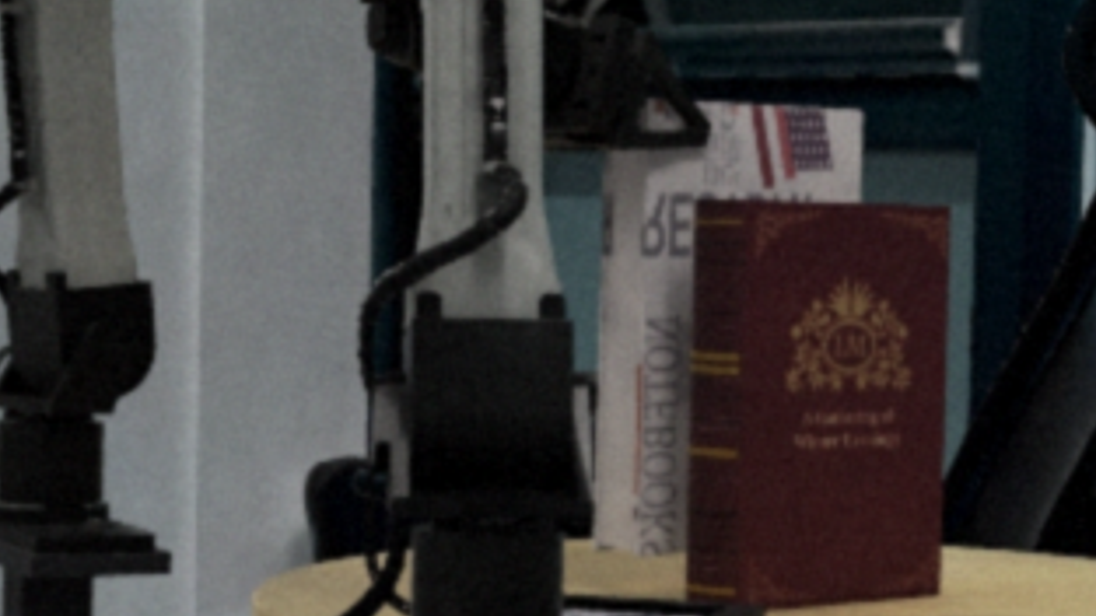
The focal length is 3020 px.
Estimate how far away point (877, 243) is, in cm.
168.9
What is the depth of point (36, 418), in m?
1.757
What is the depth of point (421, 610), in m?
1.220
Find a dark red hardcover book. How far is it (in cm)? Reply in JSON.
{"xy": [793, 505], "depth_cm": 165.9}
